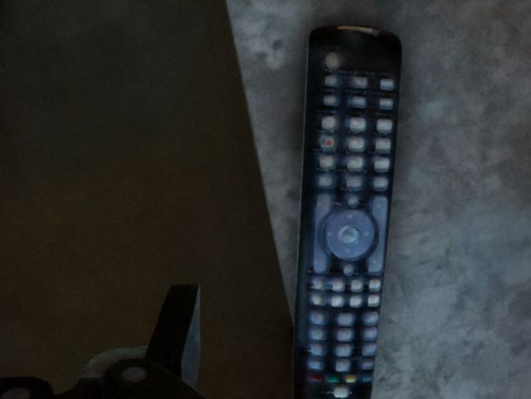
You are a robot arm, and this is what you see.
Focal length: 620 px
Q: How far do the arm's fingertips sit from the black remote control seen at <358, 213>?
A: 147 millimeters
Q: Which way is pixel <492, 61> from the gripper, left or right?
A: Right
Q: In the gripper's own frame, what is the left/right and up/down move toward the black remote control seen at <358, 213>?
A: Right 22 millimeters, down 22 millimeters
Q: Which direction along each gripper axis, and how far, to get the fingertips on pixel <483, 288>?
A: Right 99 millimeters, down 75 millimeters, forward 169 millimeters
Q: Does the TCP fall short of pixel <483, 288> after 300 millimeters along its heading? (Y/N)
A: N
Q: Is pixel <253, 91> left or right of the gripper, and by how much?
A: Left 30 millimeters
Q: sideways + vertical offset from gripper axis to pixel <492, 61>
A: Right 95 millimeters, up 50 millimeters
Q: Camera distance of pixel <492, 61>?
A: 327 millimeters
